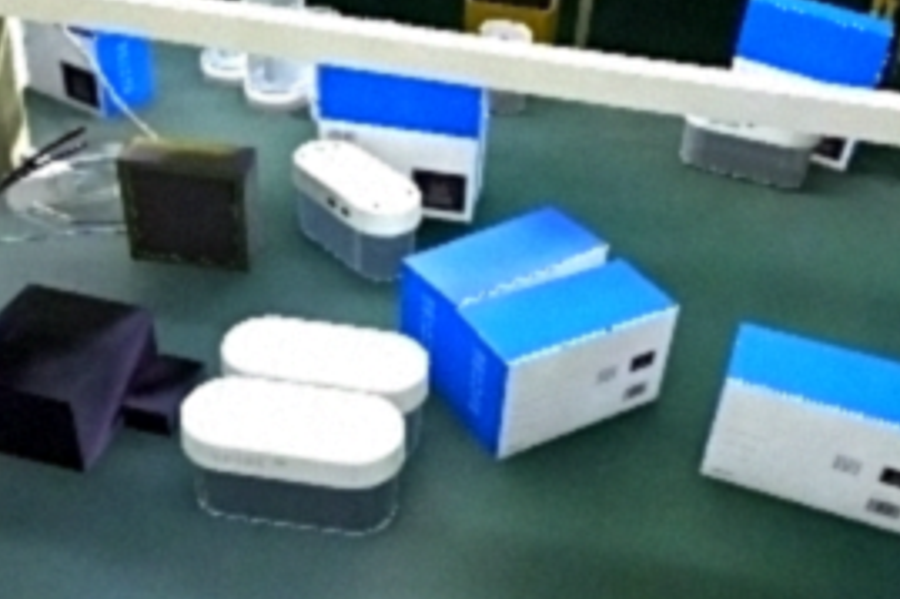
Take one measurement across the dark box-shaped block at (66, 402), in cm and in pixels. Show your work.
Real size ≈ 15.7 cm
Opposite edges: (52, 465), (90, 295)
Apparent size = √((90 − 52)² + (465 − 295)²) = 174 px
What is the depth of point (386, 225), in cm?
108.1
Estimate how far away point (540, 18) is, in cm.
182.8
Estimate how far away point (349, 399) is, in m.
0.834
